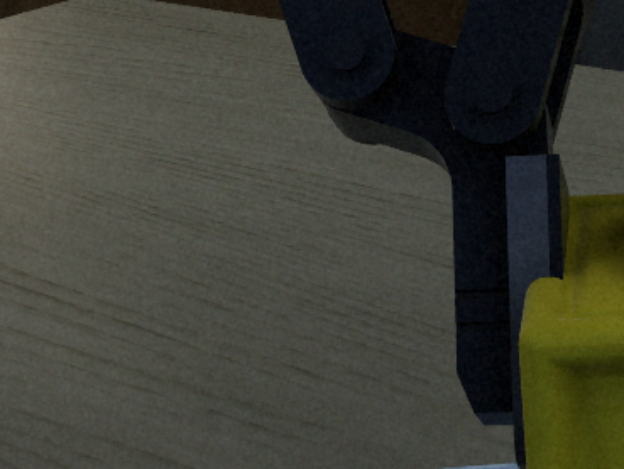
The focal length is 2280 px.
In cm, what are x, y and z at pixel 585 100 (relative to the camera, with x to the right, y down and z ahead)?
(8.3, -4.1, 69.1)

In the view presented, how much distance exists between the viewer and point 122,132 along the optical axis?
0.72 metres

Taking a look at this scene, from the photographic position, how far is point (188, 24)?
85.7cm

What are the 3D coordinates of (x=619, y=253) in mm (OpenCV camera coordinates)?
(38, 2, 281)

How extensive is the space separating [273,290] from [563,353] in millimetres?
305

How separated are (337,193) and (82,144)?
0.375 feet

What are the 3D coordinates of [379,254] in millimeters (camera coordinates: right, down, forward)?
(17, 5, 577)

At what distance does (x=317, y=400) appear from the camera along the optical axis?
0.49 meters

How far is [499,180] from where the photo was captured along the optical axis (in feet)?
0.93

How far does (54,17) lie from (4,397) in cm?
40.2

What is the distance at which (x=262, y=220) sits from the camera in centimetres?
61.6

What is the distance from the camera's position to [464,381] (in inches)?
10.96

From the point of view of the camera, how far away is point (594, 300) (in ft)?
0.87

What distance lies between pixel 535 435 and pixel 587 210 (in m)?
0.05

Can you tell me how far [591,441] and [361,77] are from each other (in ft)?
0.18

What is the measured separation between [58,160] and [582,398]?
0.45 m

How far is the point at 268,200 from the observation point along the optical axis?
2.077 feet

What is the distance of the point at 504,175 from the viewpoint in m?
0.28
